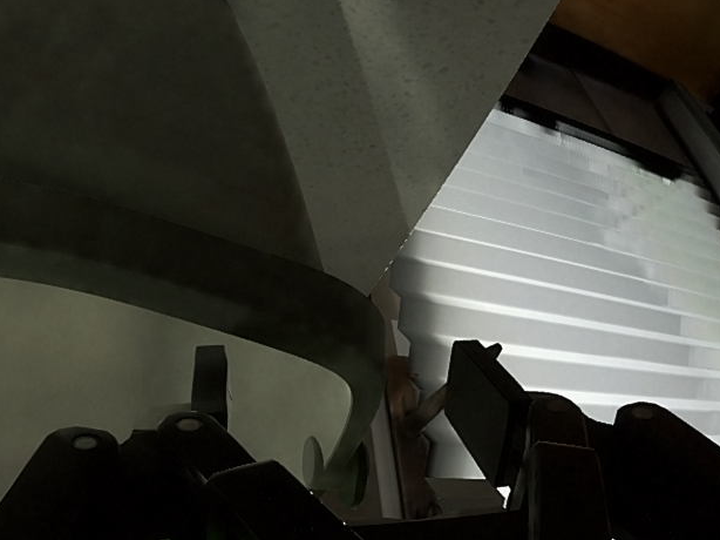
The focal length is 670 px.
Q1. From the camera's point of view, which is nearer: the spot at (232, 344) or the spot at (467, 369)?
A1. the spot at (467, 369)

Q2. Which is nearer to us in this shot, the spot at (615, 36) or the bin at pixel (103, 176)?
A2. That's the bin at pixel (103, 176).

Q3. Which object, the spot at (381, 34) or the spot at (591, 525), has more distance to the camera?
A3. It's the spot at (381, 34).

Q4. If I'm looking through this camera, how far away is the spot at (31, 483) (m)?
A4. Somewhere near 0.091 meters.

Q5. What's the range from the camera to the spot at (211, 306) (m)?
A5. 0.148 meters from the camera.

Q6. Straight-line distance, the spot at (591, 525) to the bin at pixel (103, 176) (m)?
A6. 0.136 meters

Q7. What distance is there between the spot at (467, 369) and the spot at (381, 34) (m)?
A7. I get 0.220 meters.

